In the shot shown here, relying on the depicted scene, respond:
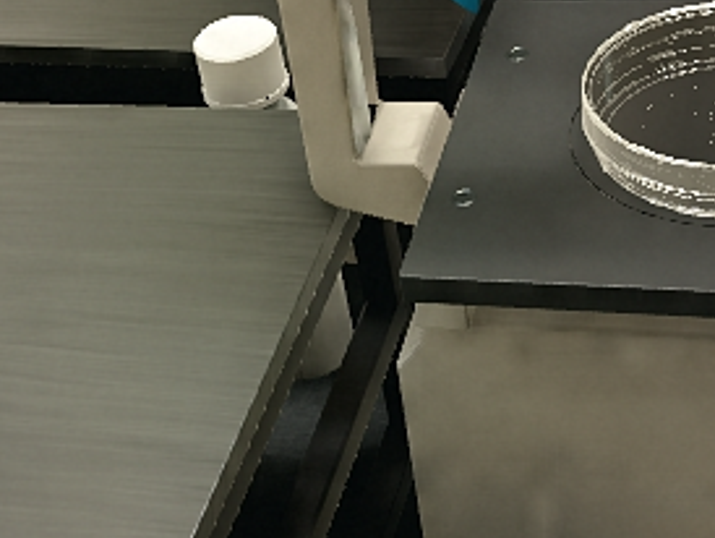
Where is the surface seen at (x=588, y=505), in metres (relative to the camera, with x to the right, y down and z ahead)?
(0.087, 0.089, 0.654)

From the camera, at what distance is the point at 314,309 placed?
2.016ft

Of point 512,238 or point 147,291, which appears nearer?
point 512,238

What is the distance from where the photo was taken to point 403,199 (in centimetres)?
62.0

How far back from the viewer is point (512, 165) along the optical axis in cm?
59.4

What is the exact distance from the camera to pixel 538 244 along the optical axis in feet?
1.832

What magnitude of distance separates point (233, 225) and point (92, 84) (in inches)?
17.87

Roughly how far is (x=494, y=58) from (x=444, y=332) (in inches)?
4.26

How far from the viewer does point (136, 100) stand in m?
1.038

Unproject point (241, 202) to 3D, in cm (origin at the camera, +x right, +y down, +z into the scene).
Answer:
(-4.3, -2.5, 64.4)

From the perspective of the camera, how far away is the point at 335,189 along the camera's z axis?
625mm

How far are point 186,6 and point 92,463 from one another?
12.47 inches

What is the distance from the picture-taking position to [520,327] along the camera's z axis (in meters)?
0.607

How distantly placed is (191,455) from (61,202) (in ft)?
0.529

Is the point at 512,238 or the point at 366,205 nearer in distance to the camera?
the point at 512,238

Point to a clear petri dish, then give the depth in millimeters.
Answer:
[669, 79], 583 millimeters

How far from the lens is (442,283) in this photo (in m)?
0.552
